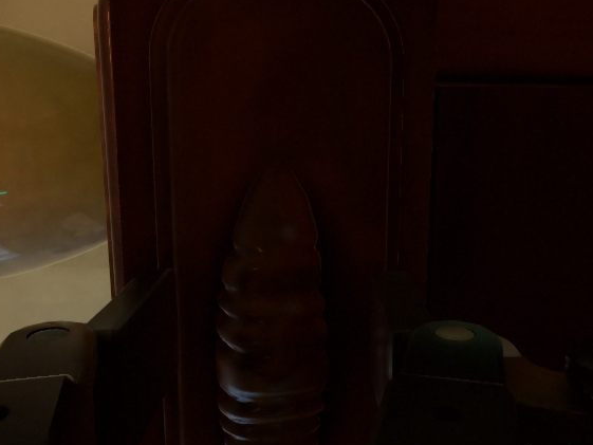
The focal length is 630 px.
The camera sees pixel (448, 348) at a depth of 78 mm.
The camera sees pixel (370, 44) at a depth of 135 mm.
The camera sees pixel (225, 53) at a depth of 131 mm.
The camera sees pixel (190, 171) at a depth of 134 mm.
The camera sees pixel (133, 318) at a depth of 98 mm.
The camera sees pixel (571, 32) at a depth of 295 mm.
